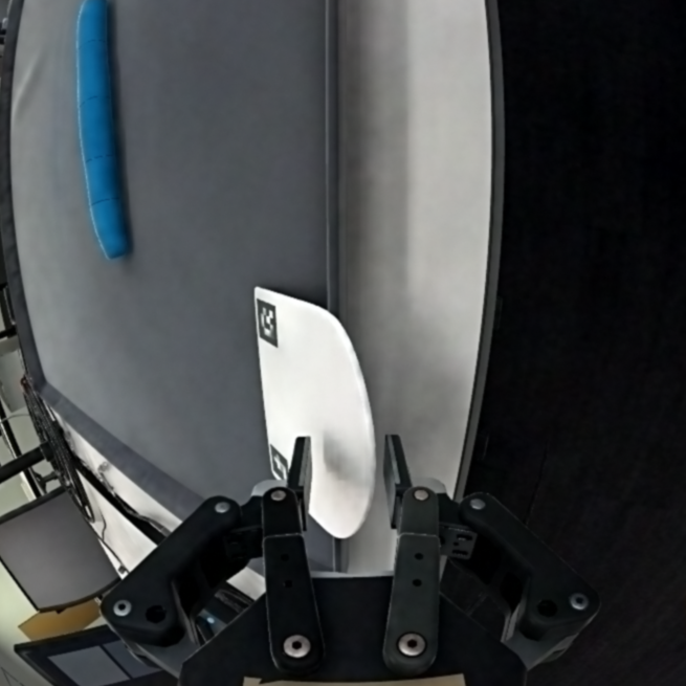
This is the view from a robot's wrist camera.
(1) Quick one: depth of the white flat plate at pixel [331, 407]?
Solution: I'd estimate 6.1 in.
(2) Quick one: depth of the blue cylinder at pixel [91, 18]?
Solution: I'd estimate 7.3 in.
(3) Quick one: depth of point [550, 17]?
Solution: I'd estimate 20.4 in.
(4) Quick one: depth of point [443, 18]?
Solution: I'd estimate 4.3 in.
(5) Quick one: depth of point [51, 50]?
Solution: I'd estimate 10.3 in.
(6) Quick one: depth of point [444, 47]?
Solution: I'd estimate 4.5 in.
